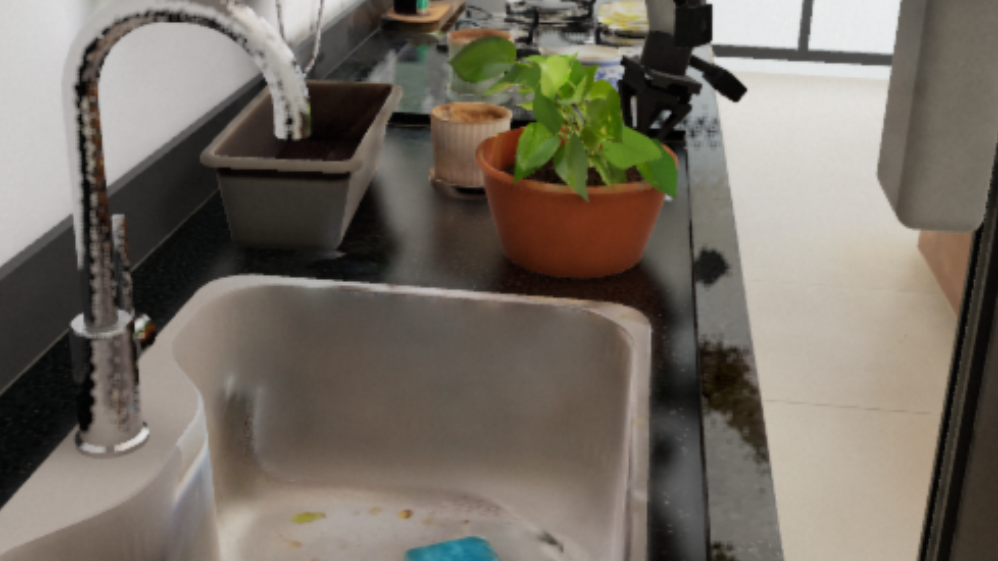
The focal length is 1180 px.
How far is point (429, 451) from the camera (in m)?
1.214
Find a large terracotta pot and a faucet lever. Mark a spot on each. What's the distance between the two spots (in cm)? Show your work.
Large terracotta pot: at (582, 192), depth ≈ 114.4 cm
Faucet lever: at (145, 329), depth ≈ 91.2 cm
Difference in the image plane ≈ 36.5 cm
Depth difference = 114.4 − 91.2 = 23.2 cm
Total distance = √(difference in the image plane² + depth difference²) = √(36.5² + 23.2²) = 43.2 cm
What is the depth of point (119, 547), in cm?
83.2
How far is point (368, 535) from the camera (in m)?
1.151
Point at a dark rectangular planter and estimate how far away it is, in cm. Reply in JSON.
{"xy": [331, 182], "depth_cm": 122.5}
